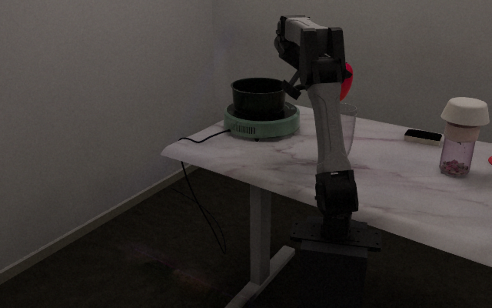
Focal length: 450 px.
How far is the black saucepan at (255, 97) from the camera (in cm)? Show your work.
Real size ≈ 17.9 cm
Endpoints: (233, 97), (285, 97)
Apparent size = 285 - 233 = 52 px
Distance = focal length × real size / apparent size = 450 × 17.9 / 52 = 154.9 cm
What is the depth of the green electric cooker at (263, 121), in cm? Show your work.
Real size ≈ 26.5 cm
Endpoints: (223, 123), (299, 120)
Apparent size = √((299 - 223)² + (123 - 120)²) = 76 px
Distance = focal length × real size / apparent size = 450 × 26.5 / 76 = 156.9 cm
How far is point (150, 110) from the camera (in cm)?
250.1
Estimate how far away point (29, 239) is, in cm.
202.8
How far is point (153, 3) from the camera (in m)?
2.349
